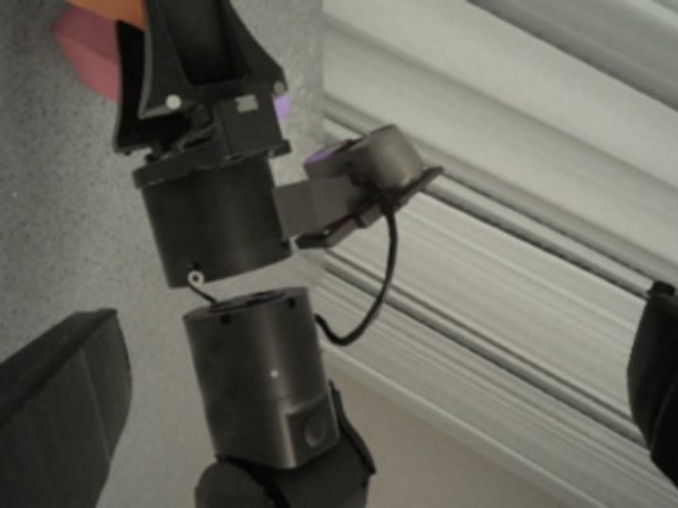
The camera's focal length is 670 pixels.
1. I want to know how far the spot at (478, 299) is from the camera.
123 cm
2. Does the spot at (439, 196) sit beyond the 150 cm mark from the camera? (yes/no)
No
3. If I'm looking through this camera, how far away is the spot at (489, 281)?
114 cm
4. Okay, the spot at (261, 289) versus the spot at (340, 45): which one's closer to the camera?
The spot at (340, 45)
